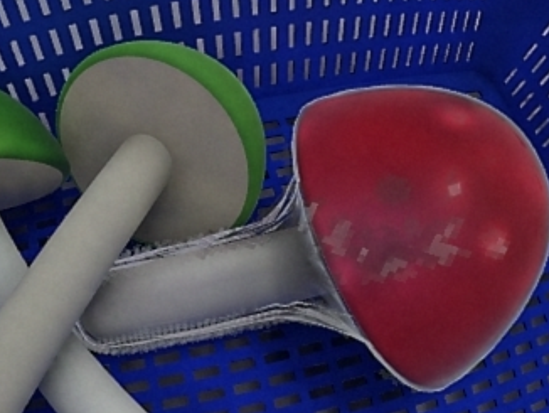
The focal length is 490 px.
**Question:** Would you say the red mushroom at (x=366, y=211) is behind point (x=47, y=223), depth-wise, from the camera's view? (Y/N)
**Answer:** N.

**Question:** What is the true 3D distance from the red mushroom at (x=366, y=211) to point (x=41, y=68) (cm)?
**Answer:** About 12.5 cm.

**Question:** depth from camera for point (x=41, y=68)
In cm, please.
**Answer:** About 15.9 cm.

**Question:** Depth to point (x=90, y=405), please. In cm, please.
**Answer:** About 12.1 cm.

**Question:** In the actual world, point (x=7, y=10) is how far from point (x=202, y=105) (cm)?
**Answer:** About 7.7 cm.

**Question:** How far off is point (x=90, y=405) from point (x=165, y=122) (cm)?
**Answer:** About 8.3 cm.

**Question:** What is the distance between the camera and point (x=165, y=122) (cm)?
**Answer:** About 13.6 cm.

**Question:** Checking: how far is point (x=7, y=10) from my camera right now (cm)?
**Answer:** About 13.9 cm.

